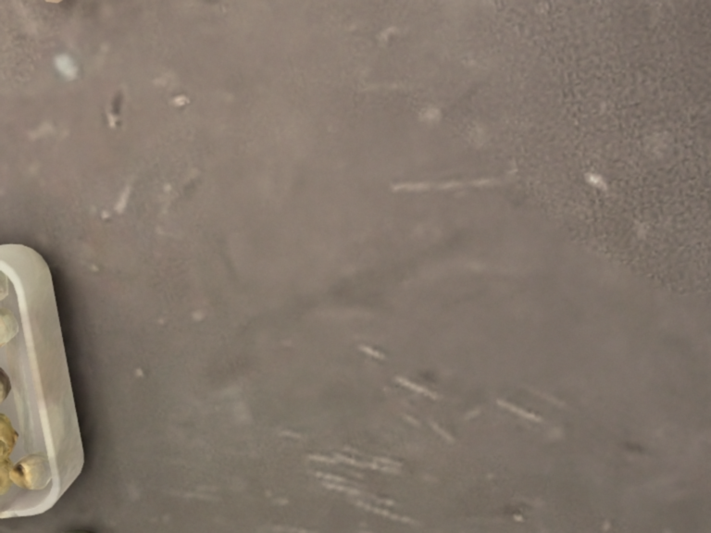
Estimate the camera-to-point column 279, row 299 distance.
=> Around 18.4cm.
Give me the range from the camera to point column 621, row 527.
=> About 19.0cm.
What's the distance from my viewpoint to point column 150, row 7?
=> Somewhere near 17.2cm.
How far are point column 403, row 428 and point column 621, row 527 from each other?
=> About 5.5cm apart.
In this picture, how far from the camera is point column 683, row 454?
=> Around 18.6cm.
